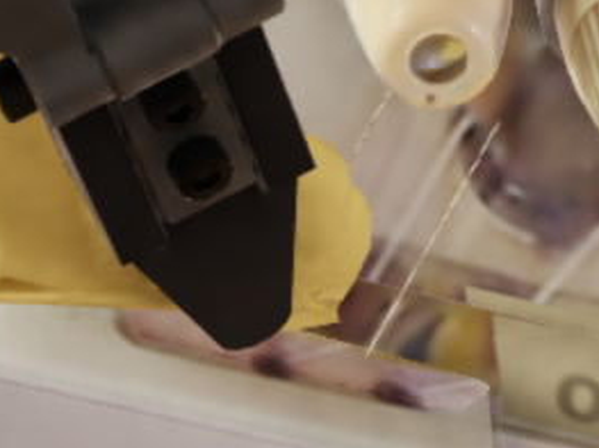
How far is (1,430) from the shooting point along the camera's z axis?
1.884 ft

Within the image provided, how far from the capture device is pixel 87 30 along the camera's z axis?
0.361 meters

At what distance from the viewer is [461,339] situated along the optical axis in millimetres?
601

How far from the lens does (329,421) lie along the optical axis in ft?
1.913

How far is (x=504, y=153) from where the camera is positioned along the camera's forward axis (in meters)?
0.574

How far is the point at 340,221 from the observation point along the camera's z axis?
0.425 meters

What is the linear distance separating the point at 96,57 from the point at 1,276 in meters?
0.057

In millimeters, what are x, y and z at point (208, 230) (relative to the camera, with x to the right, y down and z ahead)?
(-9, 1, 408)

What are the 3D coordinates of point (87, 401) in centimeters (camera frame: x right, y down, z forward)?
(-2.8, 2.3, 57.2)

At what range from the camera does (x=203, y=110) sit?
38.2 centimetres

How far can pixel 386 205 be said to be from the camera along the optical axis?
22.78 inches

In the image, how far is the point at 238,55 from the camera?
0.384m

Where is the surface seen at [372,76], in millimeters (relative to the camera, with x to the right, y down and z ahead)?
(9, -19, 565)
